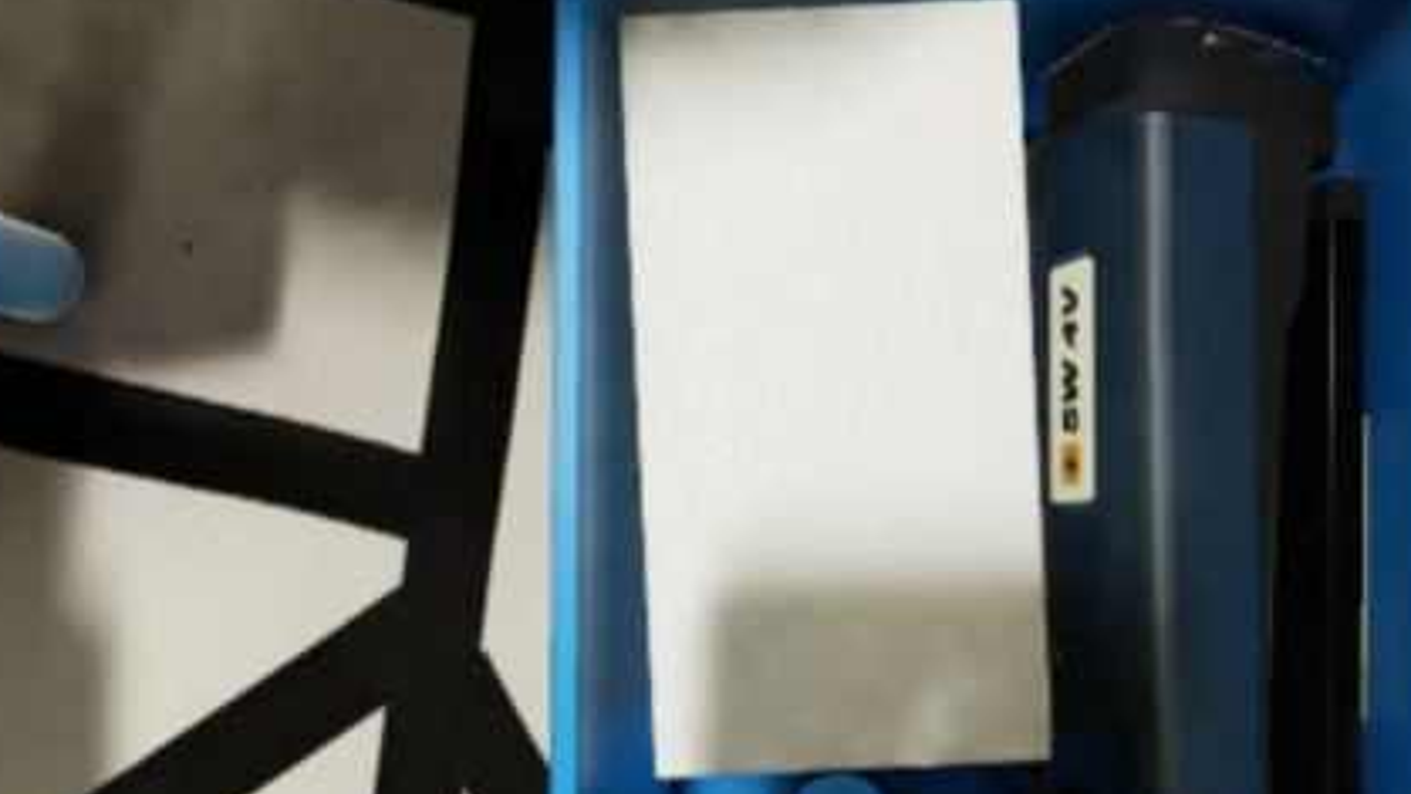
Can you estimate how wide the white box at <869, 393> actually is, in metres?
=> Probably around 0.057 m.
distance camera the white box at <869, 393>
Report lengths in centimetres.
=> It's roughly 18.2 cm from the lens.
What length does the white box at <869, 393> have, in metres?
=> Roughly 0.111 m at its longest.
